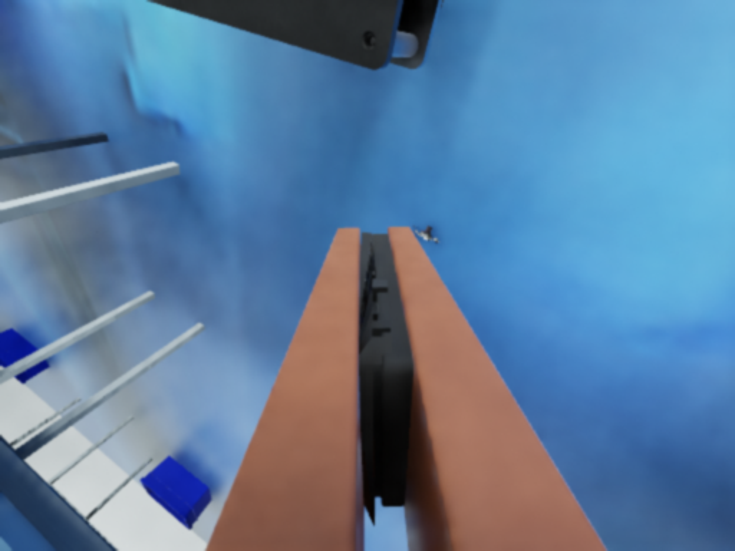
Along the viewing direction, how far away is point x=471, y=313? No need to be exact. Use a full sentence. Along the camera's viewing axis, point x=471, y=313 is 81cm out.
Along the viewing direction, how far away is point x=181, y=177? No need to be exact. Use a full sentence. Along the camera's viewing axis, point x=181, y=177 is 108cm out.
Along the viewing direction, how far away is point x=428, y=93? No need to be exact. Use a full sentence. Along the camera's viewing axis, point x=428, y=93 is 62cm out.
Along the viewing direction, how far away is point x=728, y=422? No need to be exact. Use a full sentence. Along the camera's viewing axis, point x=728, y=422 is 65cm out.
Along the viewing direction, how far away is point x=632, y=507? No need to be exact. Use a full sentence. Along the camera's viewing axis, point x=632, y=507 is 87cm out.
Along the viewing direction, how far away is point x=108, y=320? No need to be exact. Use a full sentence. Along the camera's viewing axis, point x=108, y=320 is 146cm out.
